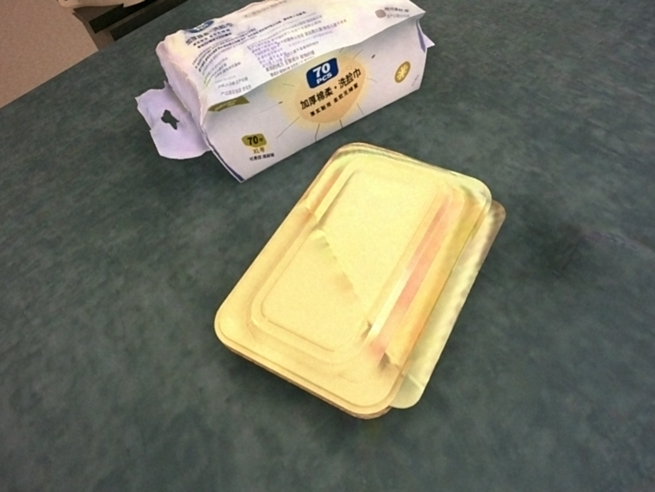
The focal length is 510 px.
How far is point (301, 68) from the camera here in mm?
418

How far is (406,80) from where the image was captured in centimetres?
49.7

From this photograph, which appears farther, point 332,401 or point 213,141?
point 213,141

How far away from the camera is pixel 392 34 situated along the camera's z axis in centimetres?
45.5

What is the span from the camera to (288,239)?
36.9 centimetres

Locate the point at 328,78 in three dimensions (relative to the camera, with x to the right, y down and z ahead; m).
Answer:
(0.001, -0.144, 0.443)

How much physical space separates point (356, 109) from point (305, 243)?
0.623 feet

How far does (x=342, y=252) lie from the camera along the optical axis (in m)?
0.344

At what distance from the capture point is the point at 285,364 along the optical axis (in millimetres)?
316

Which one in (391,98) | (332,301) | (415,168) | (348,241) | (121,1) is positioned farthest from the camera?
(121,1)

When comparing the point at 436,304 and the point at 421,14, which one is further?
the point at 421,14

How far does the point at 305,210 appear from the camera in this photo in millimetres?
382

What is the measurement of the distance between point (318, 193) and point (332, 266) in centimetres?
7.4

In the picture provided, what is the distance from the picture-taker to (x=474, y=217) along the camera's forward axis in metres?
0.355

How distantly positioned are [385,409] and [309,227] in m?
0.134

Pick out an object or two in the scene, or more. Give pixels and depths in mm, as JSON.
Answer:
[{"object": "lidded food box", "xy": [316, 287], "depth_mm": 332}, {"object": "wipes packet", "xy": [265, 63], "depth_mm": 412}]

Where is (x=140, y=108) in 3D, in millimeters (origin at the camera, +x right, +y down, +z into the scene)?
(-166, -122, 460)
